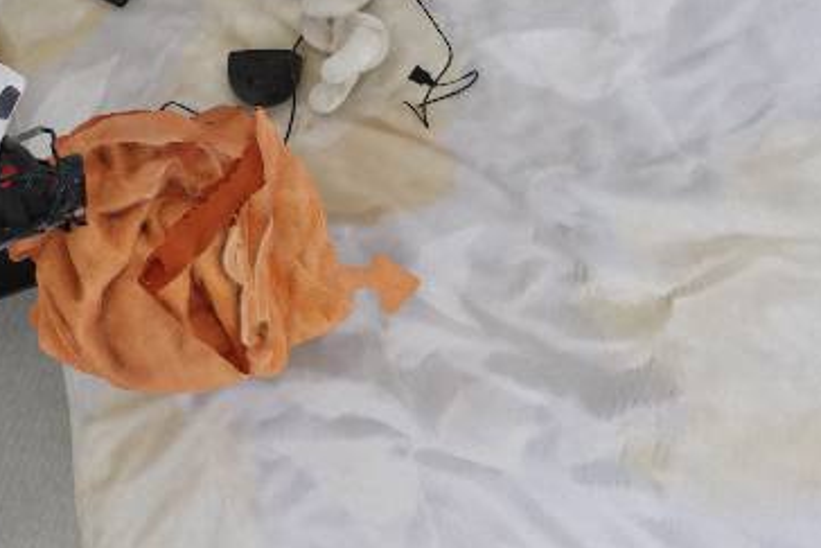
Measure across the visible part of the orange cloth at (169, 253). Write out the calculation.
Real size: about 33.3 cm
Opposite edges: (34, 325), (310, 179)
Apparent size = sqrt((310 - 34)^2 + (325 - 179)^2) = 312 px
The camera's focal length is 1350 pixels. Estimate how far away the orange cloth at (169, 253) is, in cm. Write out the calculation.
Distance = focal length * real size / apparent size = 1350 * 33.3 / 312 = 144.1 cm
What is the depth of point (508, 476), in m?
1.433
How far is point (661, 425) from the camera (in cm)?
138.7
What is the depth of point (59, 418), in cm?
250.8
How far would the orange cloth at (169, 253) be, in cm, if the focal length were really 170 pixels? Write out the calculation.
Distance = focal length * real size / apparent size = 170 * 33.3 / 312 = 18.1 cm
